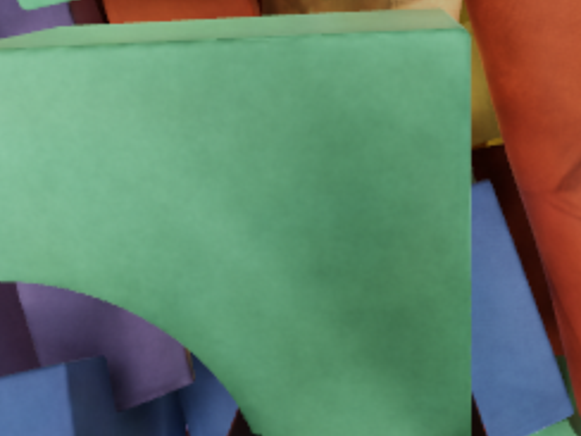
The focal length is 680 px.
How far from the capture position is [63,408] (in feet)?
0.544

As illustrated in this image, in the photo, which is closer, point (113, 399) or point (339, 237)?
point (339, 237)

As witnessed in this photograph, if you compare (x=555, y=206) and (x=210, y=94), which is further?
(x=555, y=206)

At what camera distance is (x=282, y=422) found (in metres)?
0.115

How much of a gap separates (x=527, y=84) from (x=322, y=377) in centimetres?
10.0

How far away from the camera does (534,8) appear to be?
0.161m

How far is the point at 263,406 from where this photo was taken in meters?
0.114

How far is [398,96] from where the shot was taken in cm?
9.3

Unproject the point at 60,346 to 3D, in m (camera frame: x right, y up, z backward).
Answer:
(-0.060, -0.034, -0.190)

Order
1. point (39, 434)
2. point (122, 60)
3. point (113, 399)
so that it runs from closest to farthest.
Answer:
point (122, 60), point (39, 434), point (113, 399)

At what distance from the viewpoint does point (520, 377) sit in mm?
188

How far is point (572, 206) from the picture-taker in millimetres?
173

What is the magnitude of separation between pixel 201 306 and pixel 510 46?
0.354 feet

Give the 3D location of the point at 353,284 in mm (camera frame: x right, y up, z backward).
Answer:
(10, -10, -104)

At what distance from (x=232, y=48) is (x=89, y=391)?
11.3 centimetres

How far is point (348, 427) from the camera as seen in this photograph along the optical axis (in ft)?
0.373

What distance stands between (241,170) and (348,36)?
25mm

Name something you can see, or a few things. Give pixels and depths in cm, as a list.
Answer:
- big green arch block (141, 153): 10.1 cm
